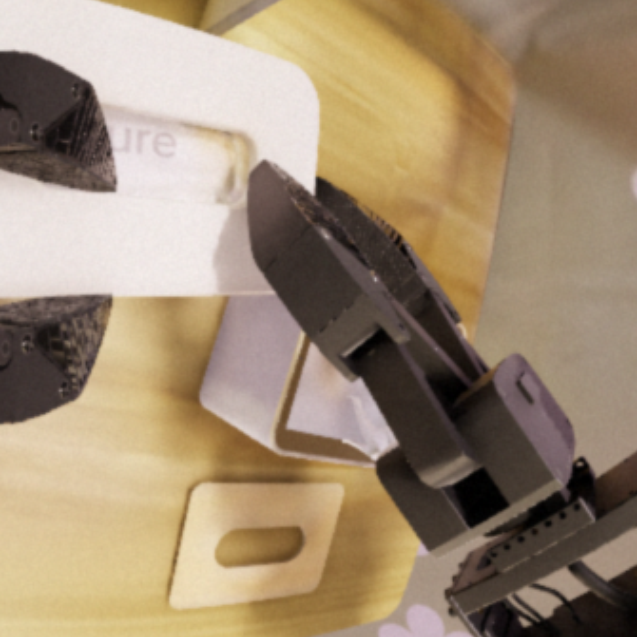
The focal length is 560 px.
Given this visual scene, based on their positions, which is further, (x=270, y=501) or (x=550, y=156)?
(x=550, y=156)

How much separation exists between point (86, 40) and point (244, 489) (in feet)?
0.94

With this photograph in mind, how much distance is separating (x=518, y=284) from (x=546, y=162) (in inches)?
5.46

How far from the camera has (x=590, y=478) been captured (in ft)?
0.68

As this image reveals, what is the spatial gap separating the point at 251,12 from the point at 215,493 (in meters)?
0.29

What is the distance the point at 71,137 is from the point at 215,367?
206 millimetres

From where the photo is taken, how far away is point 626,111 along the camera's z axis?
1.426 ft

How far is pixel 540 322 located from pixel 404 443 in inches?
16.74

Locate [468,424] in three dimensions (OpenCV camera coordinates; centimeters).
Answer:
(5.0, 3.5, 17.7)

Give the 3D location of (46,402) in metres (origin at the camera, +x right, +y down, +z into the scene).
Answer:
(-0.071, 0.023, 0.134)

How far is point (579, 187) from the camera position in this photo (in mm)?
521

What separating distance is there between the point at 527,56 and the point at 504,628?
0.50 metres

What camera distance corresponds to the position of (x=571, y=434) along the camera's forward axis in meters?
0.22

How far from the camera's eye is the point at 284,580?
39.1 cm

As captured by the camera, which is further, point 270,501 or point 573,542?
point 270,501

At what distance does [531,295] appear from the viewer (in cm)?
56.8

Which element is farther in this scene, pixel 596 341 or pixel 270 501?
pixel 596 341

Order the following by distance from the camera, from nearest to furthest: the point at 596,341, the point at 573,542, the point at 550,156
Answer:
the point at 573,542
the point at 596,341
the point at 550,156

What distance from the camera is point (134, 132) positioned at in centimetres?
20.8

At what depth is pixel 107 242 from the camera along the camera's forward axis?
18.4cm

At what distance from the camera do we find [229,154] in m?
0.24

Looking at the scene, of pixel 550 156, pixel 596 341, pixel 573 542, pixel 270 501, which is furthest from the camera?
pixel 550 156

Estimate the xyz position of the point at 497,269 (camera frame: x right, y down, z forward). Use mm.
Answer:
(207, -55, 618)
